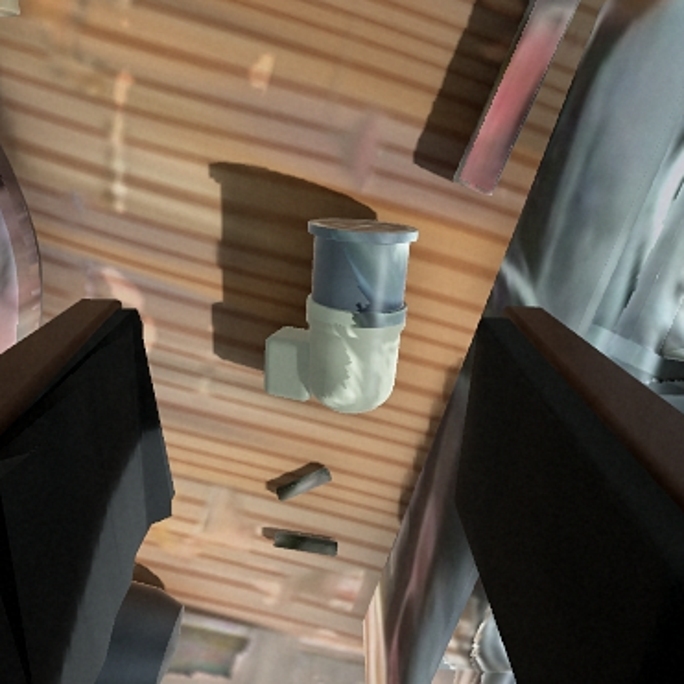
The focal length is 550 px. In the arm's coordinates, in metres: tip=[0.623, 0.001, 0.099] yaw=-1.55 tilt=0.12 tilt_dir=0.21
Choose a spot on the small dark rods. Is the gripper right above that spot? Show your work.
Small dark rods: at (283, 539)
Going straight down, the gripper lands at: (320, 305)
Error right in the image ≈ -0.009 m
Error up in the image ≈ -0.070 m
Image right, in the arm's axes = (cos(yaw), sin(yaw)) = (cos(-1.55), sin(-1.55)) = (0.021, -1.000)
Image up, in the arm's axes = (-sin(yaw), cos(yaw)) = (1.000, 0.021)
Move = error right × image right + error up × image up = -0.009 × (0.021, -1.000) + (-0.070) × (1.000, 0.021) = (-0.070, 0.008) m
New position = tip + move = (0.623, 0.001) + (-0.070, 0.008) = (0.553, 0.009) m
Distance to move = √((-0.070)² + 0.008²) = 0.070 m
Lined up (within 0.02 m)? 0.070 ≥ 0.02, so no
